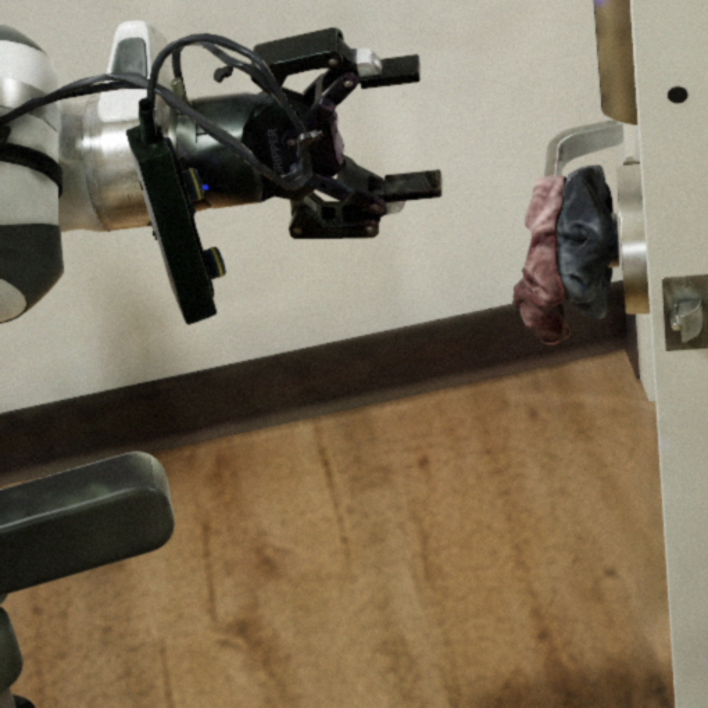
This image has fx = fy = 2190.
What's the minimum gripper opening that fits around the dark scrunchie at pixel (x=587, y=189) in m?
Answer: 0.04m
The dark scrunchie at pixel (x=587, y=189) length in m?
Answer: 0.09m
